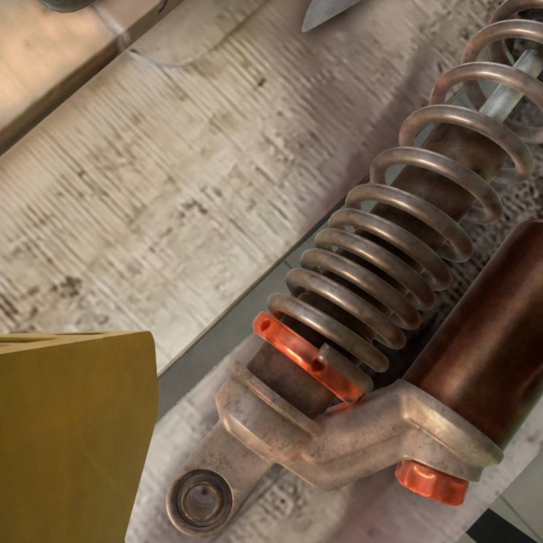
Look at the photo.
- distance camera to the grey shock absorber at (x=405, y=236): 213 mm
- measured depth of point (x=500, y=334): 214 mm
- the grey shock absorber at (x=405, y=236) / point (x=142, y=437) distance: 157 mm
